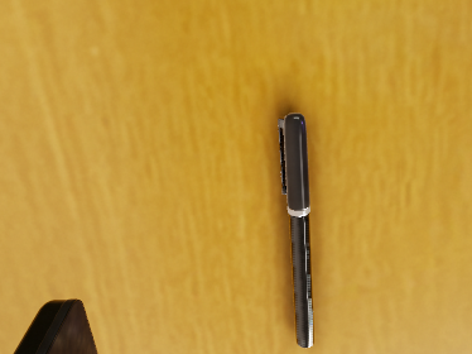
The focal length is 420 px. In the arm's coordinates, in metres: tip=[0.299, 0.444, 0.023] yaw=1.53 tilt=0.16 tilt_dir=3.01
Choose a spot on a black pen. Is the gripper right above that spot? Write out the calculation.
Black pen: at (302, 333)
Spot straight below the gripper: (281, 128)
Offset right in the picture ≈ 0.012 m
Offset up in the picture ≈ -0.118 m
Picture right, in the arm's axes = (cos(yaw), sin(yaw)) = (cos(1.53), sin(1.53)) = (0.041, 0.999)
Picture up, in the arm's axes = (-sin(yaw), cos(yaw)) = (-0.999, 0.041)
Move = offset right × picture right + offset up × picture up = 0.012 × (0.041, 0.999) + (-0.118) × (-0.999, 0.041) = (0.118, 0.007) m
Goal = tip + move = (0.299, 0.444) + (0.118, 0.007) = (0.417, 0.451) m
Distance to move = √(0.118² + 0.007²) = 0.118 m
Lined up (within 0.02 m)? 0.118 ≥ 0.02, so no
